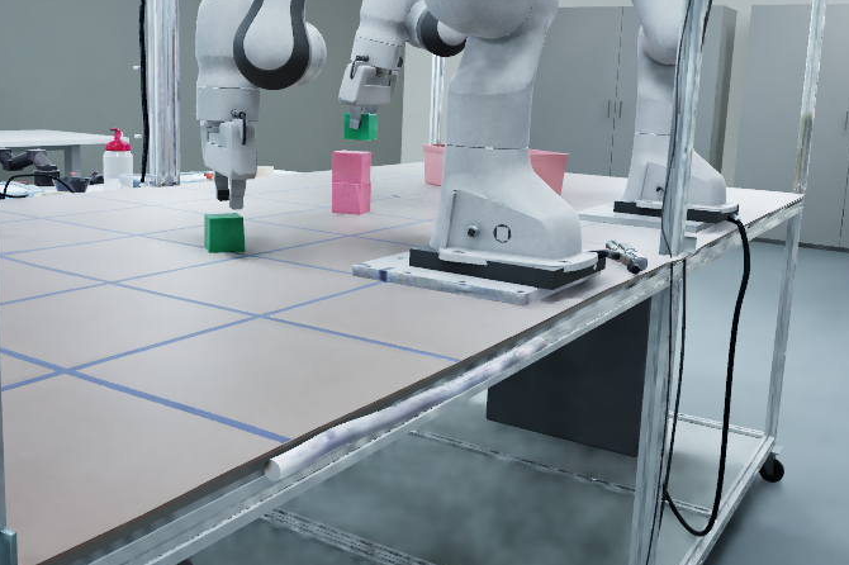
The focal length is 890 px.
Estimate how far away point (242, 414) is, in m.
0.663
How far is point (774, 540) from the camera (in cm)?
221.8
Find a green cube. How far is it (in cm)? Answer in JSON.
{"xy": [217, 229], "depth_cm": 126.8}
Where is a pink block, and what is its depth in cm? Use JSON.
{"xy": [355, 169], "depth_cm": 169.6}
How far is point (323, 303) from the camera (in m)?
1.010
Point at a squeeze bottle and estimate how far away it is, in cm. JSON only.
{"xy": [123, 170], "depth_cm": 212.9}
